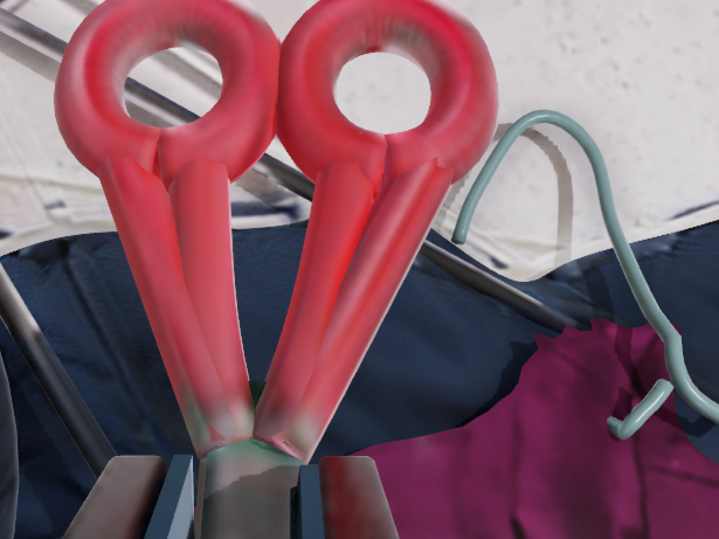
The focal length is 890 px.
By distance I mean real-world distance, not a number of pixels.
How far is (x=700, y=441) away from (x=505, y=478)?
0.079 m

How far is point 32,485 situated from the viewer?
255 millimetres

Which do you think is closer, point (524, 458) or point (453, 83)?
point (453, 83)

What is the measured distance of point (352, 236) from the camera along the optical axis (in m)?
0.114

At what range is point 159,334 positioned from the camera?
106 mm

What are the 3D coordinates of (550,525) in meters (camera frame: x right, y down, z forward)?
(0.052, 0.071, 0.247)

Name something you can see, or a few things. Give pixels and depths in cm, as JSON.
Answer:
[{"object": "red handled scissors", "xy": [270, 437], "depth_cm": 9.9}, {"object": "pale green hanger", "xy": [656, 399], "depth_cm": 27.4}]

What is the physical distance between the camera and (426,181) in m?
0.118

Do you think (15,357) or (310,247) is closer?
(310,247)

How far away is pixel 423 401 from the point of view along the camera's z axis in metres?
0.271

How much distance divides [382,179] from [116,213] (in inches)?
1.43

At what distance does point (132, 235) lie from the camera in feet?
0.366

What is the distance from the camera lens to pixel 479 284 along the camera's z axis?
1.043 feet

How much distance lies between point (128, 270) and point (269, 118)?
0.188m

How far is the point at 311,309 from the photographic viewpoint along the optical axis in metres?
0.107

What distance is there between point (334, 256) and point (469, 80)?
0.033m

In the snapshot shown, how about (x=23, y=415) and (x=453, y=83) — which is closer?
(x=453, y=83)

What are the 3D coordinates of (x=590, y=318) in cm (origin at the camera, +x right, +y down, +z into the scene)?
(8.1, 1.8, 32.2)
